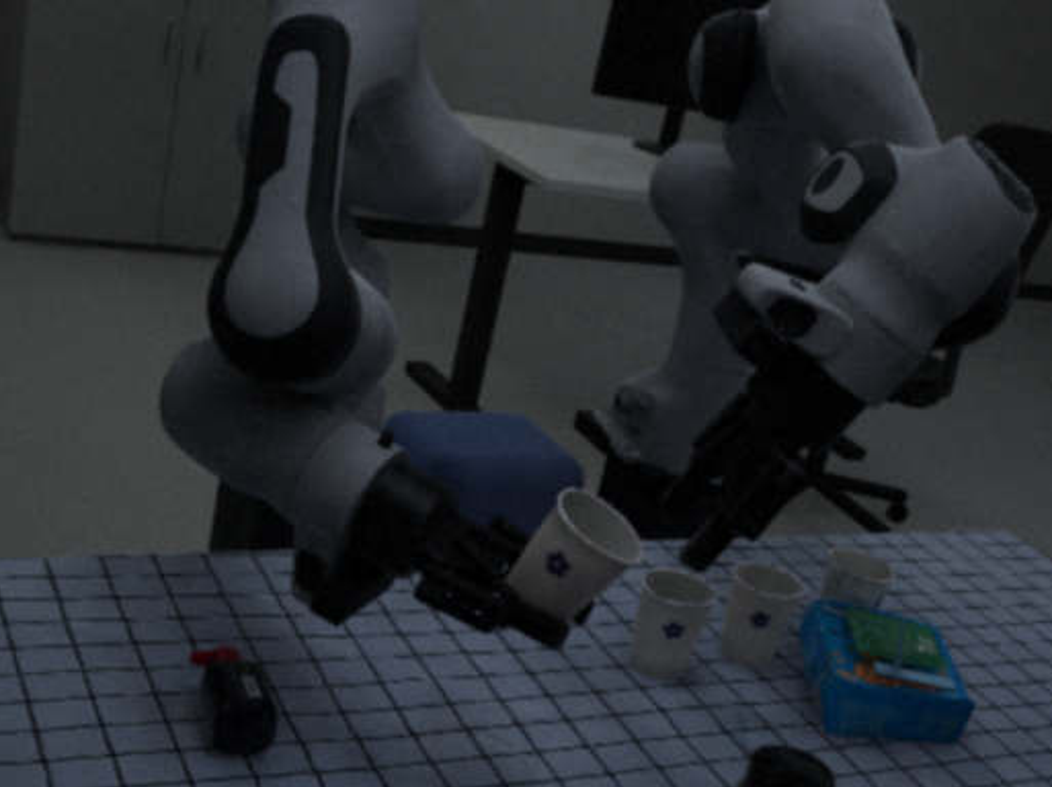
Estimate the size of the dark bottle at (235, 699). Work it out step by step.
True size ≈ 7.6 cm
Edge pixels: (223, 660), (254, 754)
Size in the image = √((254 - 223)² + (754 - 660)²) = 99 px
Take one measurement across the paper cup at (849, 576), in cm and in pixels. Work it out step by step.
True size ≈ 6.7 cm
Edge pixels: (824, 572), (889, 583)
Size in the image = √((889 - 824)² + (583 - 572)²) = 66 px
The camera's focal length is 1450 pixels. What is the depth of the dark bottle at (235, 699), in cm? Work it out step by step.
Depth = focal length · true size / size in the image = 1450 · 7.6 / 99 = 111.3 cm
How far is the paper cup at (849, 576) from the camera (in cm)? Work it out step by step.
Depth = focal length · true size / size in the image = 1450 · 6.7 / 66 = 147.2 cm
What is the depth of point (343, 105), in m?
0.990
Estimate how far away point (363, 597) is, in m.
1.061
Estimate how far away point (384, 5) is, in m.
1.042
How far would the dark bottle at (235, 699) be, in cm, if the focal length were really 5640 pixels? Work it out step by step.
Depth = focal length · true size / size in the image = 5640 · 7.6 / 99 = 433.0 cm
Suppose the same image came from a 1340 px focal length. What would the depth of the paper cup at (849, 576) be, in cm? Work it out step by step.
Depth = focal length · true size / size in the image = 1340 · 6.7 / 66 = 136.0 cm
